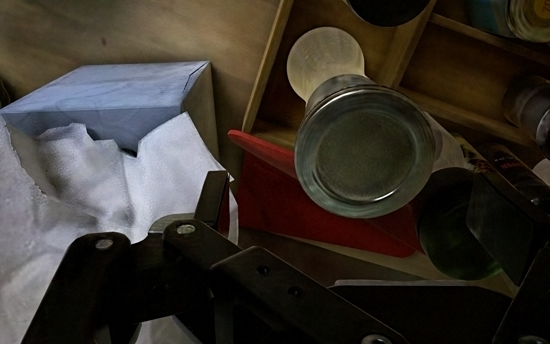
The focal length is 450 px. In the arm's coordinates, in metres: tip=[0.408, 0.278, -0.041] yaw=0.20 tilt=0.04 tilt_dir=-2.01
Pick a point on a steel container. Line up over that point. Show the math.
Steel container: at (374, 133)
Where the gripper would land: (334, 150)
Offset right in the picture ≈ 0.017 m
Offset up in the picture ≈ 0.008 m
Picture right, in the arm's axes = (cos(yaw), sin(yaw)) = (cos(0.20), sin(0.20)) = (0.980, 0.199)
Picture up, in the arm's axes = (-sin(yaw), cos(yaw)) = (-0.199, 0.980)
Move = offset right × picture right + offset up × picture up = 0.017 × (0.980, 0.199) + 0.008 × (-0.199, 0.980) = (0.015, 0.011) m
Goal = tip + move = (0.408, 0.278) + (0.015, 0.011) = (0.423, 0.289) m
Distance to move = √(0.015² + 0.011²) = 0.019 m
Lined up to begin with (within 0.02 m)? 0.019 < 0.02, so yes
